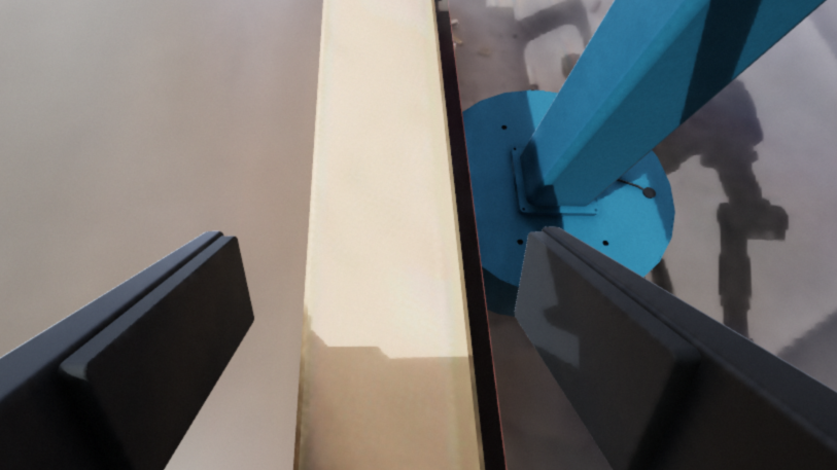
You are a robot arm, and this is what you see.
Query: I'm trying to aim at the spot at pixel (379, 91) — tell me the sideways and up/down shift.
[1] 0.1 centimeters to the left and 4.0 centimeters up
[2] 0.1 centimeters to the left and 4.0 centimeters down
Result: [1] 0.1 centimeters to the left and 4.0 centimeters up
Query: I'm trying to aim at the spot at pixel (397, 3) — tell me the sideways and up/down shift.
[1] 0.5 centimeters to the right and 6.4 centimeters down
[2] 0.5 centimeters to the right and 6.4 centimeters up
Result: [2] 0.5 centimeters to the right and 6.4 centimeters up
Query: What is the depth gap between the gripper fingertips and the spot at pixel (379, 91), along the approach direction only?
[1] 5.3 centimeters
[2] 0.7 centimeters
[3] 2.8 centimeters
[4] 1.4 centimeters
Result: [3] 2.8 centimeters
Query: How far should the end effector advance along its axis to be level with the spot at pixel (397, 3)?
[1] 9.7 centimeters
[2] 5.1 centimeters
Result: [2] 5.1 centimeters
